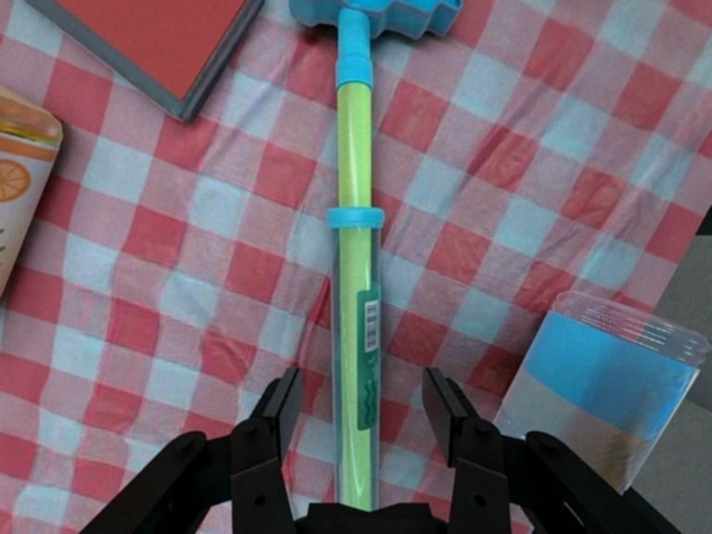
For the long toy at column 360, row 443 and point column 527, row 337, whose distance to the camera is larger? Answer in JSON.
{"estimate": "point column 527, row 337"}
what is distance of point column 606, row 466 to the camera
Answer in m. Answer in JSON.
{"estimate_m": 0.11}
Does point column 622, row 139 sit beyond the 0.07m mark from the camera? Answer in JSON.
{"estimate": true}
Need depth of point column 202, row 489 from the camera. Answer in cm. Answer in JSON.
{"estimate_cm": 8}
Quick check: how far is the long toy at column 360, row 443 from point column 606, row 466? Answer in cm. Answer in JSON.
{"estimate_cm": 12}
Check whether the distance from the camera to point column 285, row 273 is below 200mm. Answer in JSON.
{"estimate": true}
